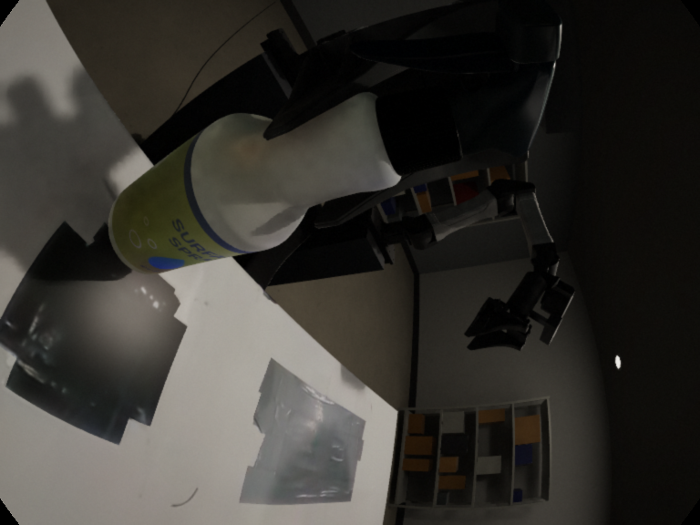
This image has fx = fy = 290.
Question: From where the camera is, is the spray bottle @ (269, 181) the more distant one compared to pixel (235, 86)? (yes/no)
Answer: no

Question: From where the camera is, is pixel (182, 254) the more distant one compared to pixel (189, 16)? (yes/no)
Answer: no

Question: From where the camera is, is pixel (222, 241) the more distant one compared to pixel (299, 293)? (yes/no)
Answer: no

Question: From where the camera is, is pixel (330, 259) the more distant one compared to pixel (69, 314)? (yes/no)
Answer: yes

Question: Give me the direct distance from pixel (222, 241) to pixel (330, 259). Roughly is fine.
Answer: 72 centimeters

